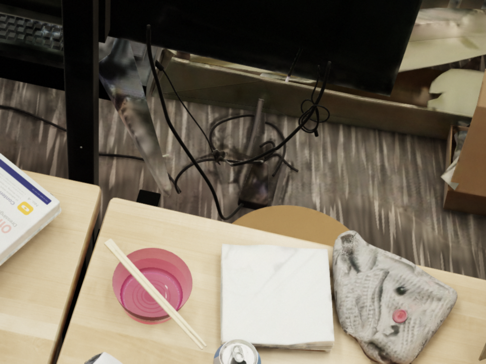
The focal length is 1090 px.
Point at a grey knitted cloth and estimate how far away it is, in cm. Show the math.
Location: (397, 295)
Edge pixels: (332, 274), (432, 337)
Span in pixels = sqrt((432 - 332)**2 + (337 - 274)**2) = 118 px
Physical span ~ 18.0 cm
Distance = focal length * physical span / span in pixels = 1090 * 18.0 / 118 = 166.3 cm
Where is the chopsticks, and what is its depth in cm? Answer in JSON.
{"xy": [156, 296], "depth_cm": 160.5}
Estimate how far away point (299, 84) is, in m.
3.01
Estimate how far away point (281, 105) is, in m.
3.09
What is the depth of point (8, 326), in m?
1.61
